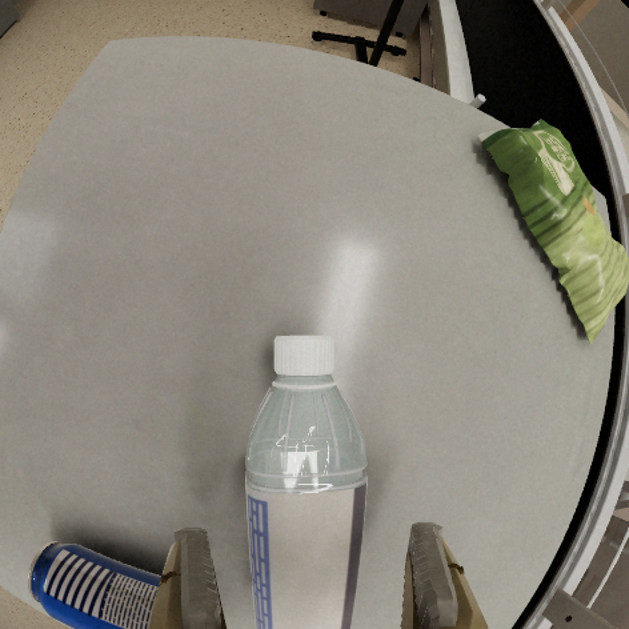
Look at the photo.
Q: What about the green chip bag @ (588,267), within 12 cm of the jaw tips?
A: no
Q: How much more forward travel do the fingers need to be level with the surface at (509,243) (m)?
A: Something like 0.053 m.
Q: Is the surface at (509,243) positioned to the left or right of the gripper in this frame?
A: Right!
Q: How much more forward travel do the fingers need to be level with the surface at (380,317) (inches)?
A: The surface at (380,317) is 1.7 in ahead.
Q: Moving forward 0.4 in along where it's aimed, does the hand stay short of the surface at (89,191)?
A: yes
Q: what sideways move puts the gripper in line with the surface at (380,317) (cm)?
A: Estimate: 4.6 cm right.
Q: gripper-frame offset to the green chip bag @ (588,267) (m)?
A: The gripper should go 0.242 m right, 0.164 m up and 0.030 m forward.
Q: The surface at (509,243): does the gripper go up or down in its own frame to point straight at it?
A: To aim directly at the surface at (509,243), the end effector must shift, in its own frame, up.
